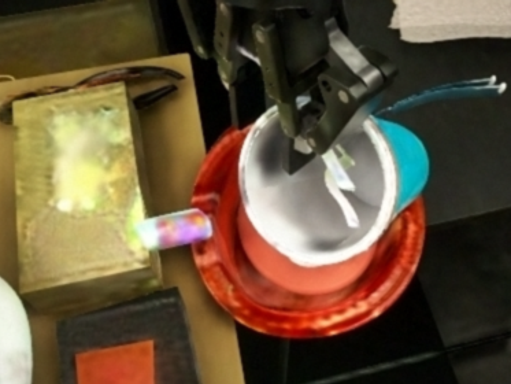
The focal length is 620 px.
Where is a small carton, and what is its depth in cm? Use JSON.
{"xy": [82, 205], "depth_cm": 43.7}
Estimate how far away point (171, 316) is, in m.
0.40
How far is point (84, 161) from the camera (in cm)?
45.4
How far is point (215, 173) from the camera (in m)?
0.46
